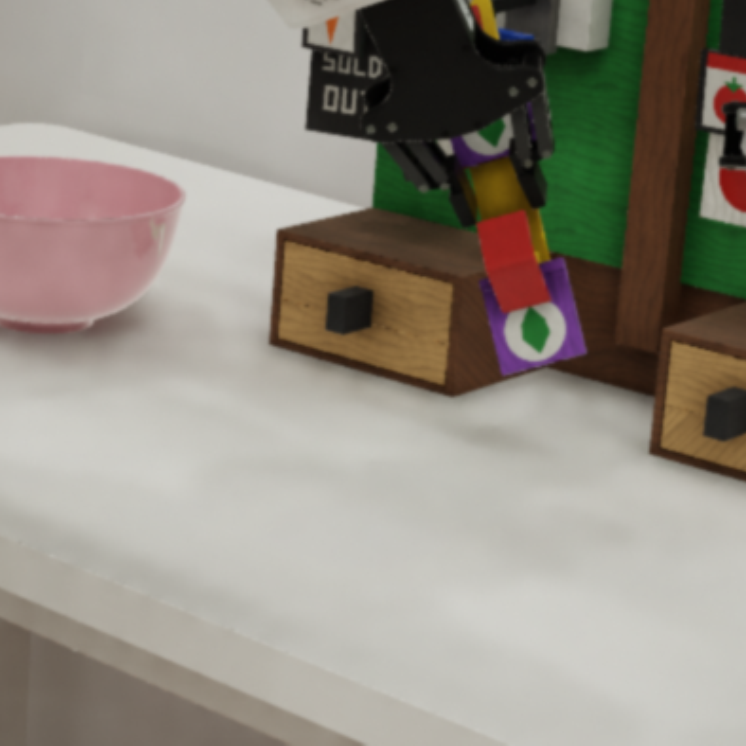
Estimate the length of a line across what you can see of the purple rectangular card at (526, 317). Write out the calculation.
Real size ≈ 4.2 cm
Opposite edges: (490, 327), (575, 305)
Size in pixels = √((575 - 490)² + (327 - 305)²) = 88 px
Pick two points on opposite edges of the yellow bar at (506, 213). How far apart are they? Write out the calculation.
Real size ≈ 7.5 cm
Opposite edges: (494, 160), (528, 308)
Size in pixels = √((528 - 494)² + (308 - 160)²) = 152 px
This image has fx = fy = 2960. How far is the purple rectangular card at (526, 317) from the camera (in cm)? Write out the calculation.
Distance from the camera = focal length · real size / size in pixels = 2960 · 4.2 / 88 = 141.3 cm
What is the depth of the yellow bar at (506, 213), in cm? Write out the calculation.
Distance from the camera = focal length · real size / size in pixels = 2960 · 7.5 / 152 = 146.1 cm
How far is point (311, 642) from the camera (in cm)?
118.4
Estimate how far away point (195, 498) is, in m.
1.344
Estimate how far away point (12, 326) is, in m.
1.589
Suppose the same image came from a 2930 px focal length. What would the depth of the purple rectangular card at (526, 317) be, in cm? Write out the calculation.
Distance from the camera = focal length · real size / size in pixels = 2930 · 4.2 / 88 = 139.8 cm
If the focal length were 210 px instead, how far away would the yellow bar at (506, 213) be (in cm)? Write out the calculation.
Distance from the camera = focal length · real size / size in pixels = 210 · 7.5 / 152 = 10.4 cm
